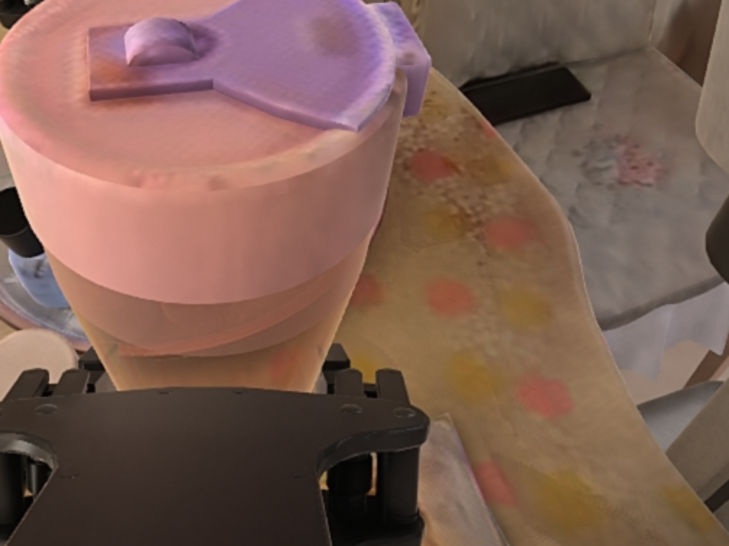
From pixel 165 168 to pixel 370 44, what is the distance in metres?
0.048

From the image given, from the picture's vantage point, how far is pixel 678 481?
0.415 metres

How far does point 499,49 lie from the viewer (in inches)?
42.02

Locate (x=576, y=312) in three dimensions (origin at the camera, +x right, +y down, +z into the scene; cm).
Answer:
(13.2, 2.7, 48.7)

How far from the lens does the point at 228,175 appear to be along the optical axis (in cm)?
10.6

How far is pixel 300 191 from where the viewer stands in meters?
0.112

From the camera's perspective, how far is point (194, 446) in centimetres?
11.6

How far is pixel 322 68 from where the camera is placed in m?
0.126

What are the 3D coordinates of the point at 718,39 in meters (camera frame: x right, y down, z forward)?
(0.124, -0.084, 0.286)

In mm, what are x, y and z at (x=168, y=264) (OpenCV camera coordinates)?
(-33, -1, 115)

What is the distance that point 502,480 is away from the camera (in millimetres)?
407

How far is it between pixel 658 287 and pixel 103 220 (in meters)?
0.853

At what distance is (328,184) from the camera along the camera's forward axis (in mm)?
115

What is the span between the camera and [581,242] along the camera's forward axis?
0.913 meters

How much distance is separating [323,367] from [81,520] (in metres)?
0.102
